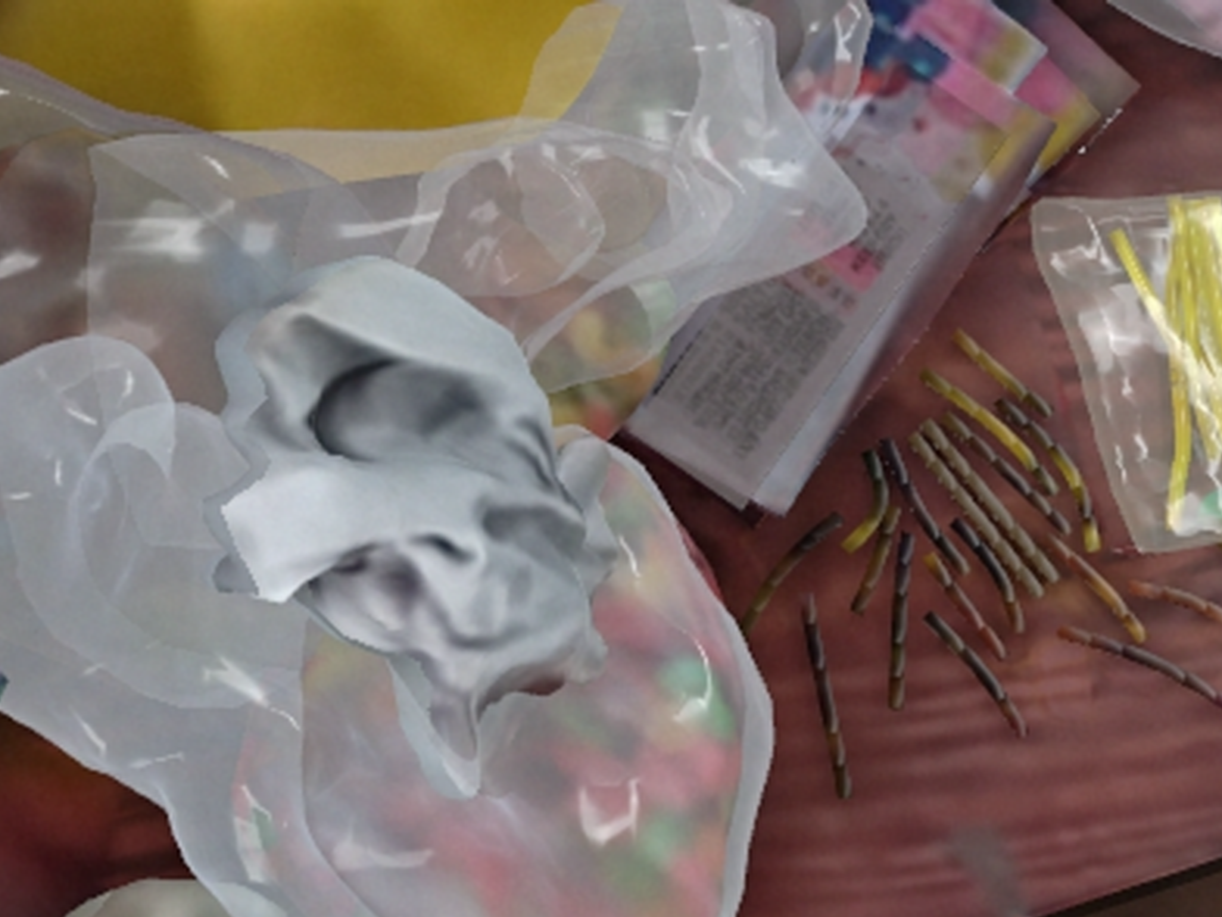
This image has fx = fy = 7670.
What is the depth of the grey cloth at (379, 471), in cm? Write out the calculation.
Physical size ≈ 12.5 cm
Edge pixels: (215, 358), (591, 617)
Size in pixels = √((591 - 215)² + (617 - 358)²) = 457 px
Depth = focal length × physical size / size in pixels = 7670 × 12.5 / 457 = 209.8 cm
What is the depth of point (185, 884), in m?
2.04
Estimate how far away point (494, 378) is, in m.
2.04
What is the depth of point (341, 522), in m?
2.00
